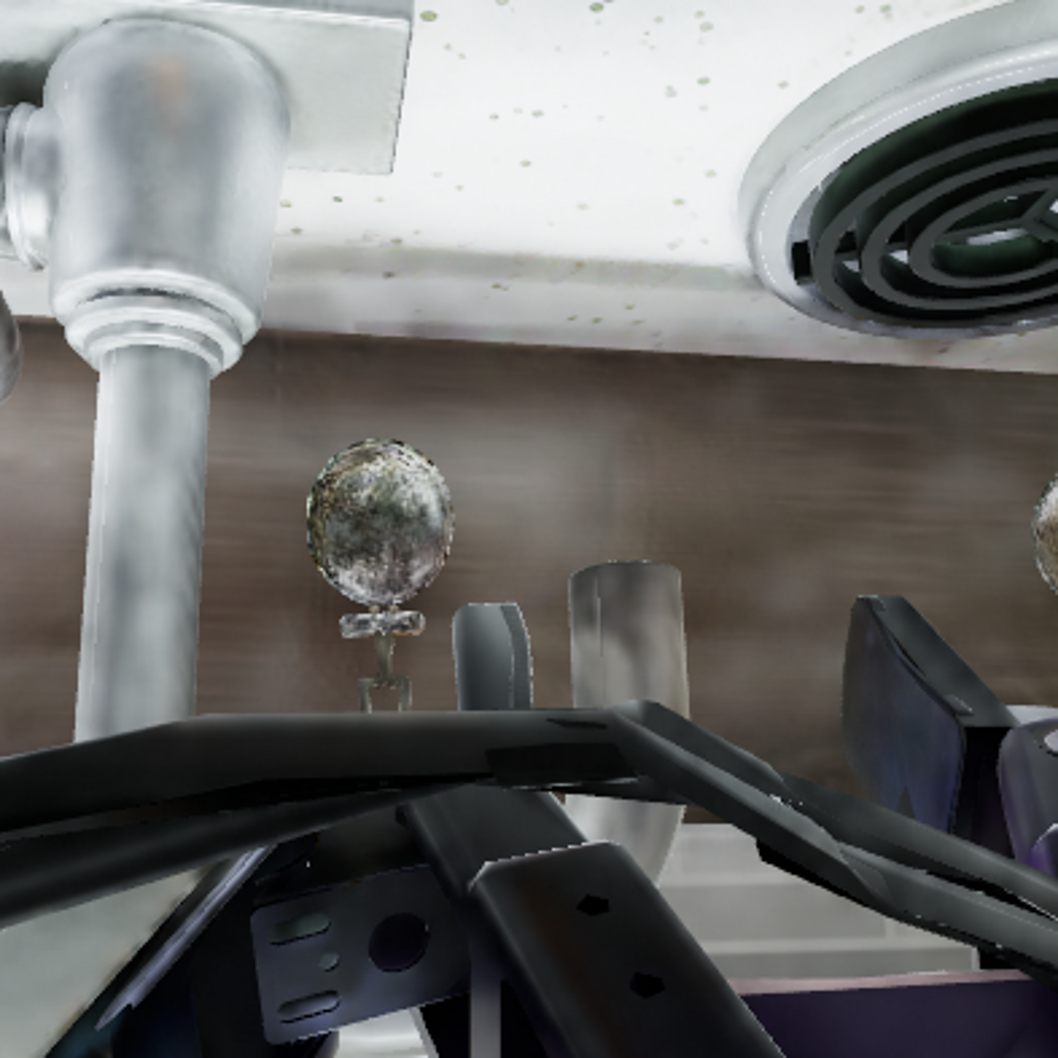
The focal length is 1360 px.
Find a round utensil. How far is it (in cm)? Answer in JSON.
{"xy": [375, 529], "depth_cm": 33.4}
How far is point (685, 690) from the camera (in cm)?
22.5
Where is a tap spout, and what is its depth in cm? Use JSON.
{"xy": [141, 534], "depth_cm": 22.8}
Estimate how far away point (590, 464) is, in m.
0.40
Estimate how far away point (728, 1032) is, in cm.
8.3
